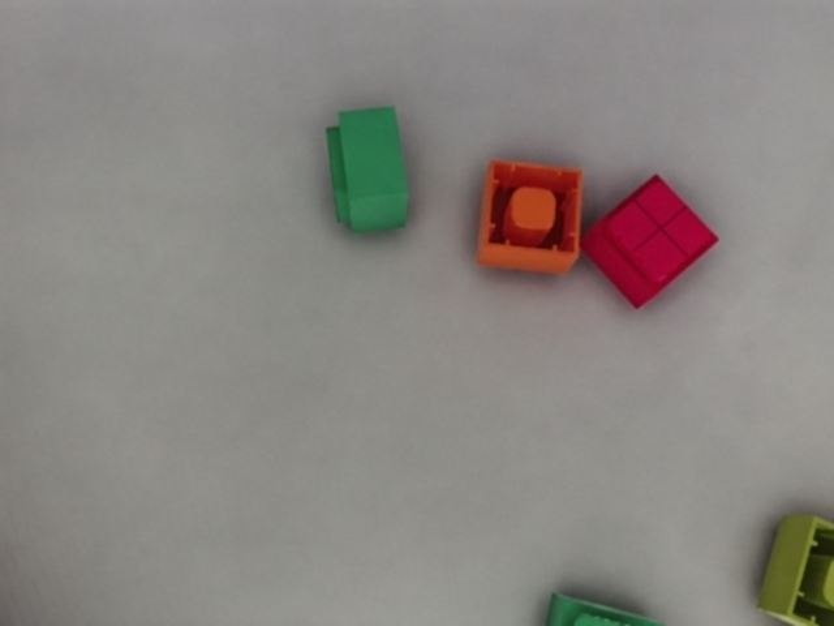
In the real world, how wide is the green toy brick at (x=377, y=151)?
24 mm
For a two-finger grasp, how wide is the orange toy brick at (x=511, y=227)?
34 mm
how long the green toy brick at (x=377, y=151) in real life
43 mm
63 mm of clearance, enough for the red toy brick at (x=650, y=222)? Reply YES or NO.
YES
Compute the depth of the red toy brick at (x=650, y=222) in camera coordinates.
258 mm
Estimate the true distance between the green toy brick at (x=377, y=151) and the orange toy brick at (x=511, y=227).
52 mm
